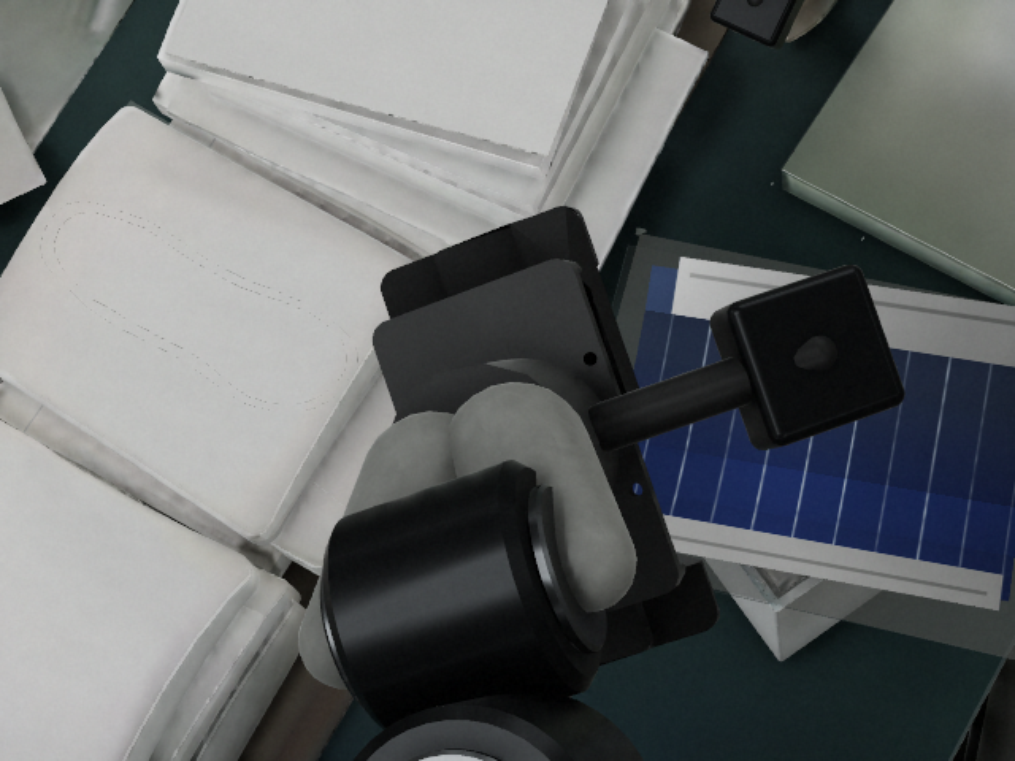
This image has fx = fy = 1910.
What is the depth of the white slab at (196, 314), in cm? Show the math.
Physical size ≈ 17.9 cm
Opposite edges: (114, 442), (279, 185)
Apparent size = √((279 - 114)² + (442 - 185)²) = 305 px
Depth = focal length · physical size / apparent size = 1910 · 17.9 / 305 = 112.1 cm
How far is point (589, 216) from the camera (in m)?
1.107
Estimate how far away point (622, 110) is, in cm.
112.6
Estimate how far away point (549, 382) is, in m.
0.519
